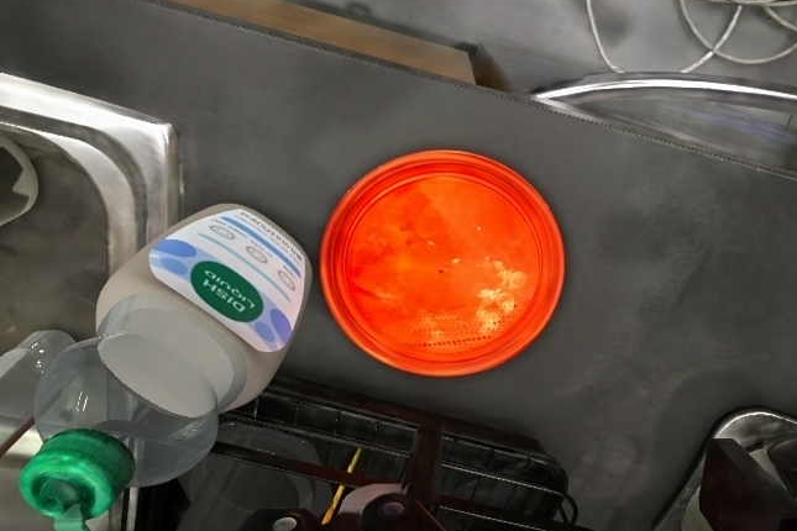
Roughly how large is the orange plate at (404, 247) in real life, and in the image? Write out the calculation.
Actual size ≈ 16.0 cm
Edge pixels: (320, 263), (564, 263)
Apparent size = 564 − 320 = 244 px
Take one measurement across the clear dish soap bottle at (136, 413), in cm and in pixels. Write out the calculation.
Actual size ≈ 6.5 cm
Edge pixels: (58, 353), (199, 461)
Apparent size = √((199 − 58)² + (461 − 353)²) = 178 px
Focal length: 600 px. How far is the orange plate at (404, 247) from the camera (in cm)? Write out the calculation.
Depth = focal length × actual size / apparent size = 600 × 16.0 / 244 = 39.3 cm
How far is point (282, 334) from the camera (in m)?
0.32
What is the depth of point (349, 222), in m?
0.39
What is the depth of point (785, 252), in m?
0.41
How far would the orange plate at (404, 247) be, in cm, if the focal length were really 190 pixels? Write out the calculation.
Depth = focal length × actual size / apparent size = 190 × 16.0 / 244 = 12.5 cm
